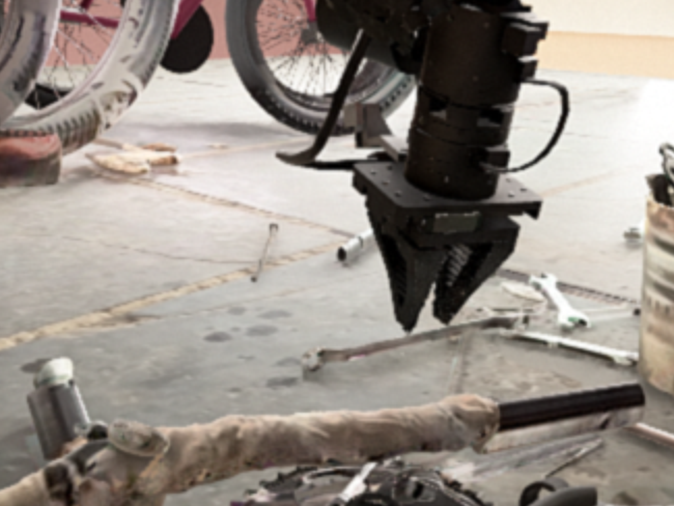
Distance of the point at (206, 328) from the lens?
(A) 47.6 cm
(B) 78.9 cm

B

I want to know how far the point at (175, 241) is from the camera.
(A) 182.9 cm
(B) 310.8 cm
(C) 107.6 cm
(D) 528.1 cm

C

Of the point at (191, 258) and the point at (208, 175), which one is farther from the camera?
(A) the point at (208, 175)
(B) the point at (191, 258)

A

